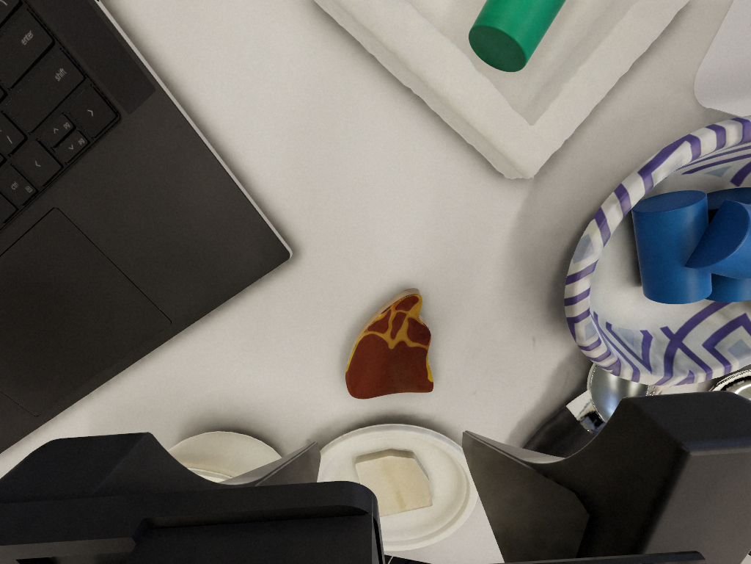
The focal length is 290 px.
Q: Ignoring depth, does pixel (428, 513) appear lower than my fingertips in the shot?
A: Yes.
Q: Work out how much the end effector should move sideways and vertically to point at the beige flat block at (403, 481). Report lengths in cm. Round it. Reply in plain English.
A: 2 centimetres to the right and 12 centimetres down should do it.
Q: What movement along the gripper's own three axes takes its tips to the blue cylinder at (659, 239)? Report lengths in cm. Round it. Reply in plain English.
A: Shift 15 centimetres to the right, 9 centimetres up and 5 centimetres forward.
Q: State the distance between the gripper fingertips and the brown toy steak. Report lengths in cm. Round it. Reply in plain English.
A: It measures 6 centimetres.
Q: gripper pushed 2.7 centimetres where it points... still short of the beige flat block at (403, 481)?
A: Yes
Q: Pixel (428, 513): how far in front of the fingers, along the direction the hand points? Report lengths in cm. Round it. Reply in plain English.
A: 6 centimetres from the fingertips.
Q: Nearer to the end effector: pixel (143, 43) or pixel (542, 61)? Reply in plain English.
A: That would be pixel (542, 61).
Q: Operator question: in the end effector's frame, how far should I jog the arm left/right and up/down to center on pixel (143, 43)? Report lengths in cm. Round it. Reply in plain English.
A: The in-plane displacement from the gripper axis to pixel (143, 43) amounts to 13 centimetres to the left and 19 centimetres up.
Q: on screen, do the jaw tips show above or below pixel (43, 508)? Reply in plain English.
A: In the picture, the jaw tips are above pixel (43, 508).
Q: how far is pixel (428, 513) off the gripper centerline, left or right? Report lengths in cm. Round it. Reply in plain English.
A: Roughly 4 centimetres to the right.
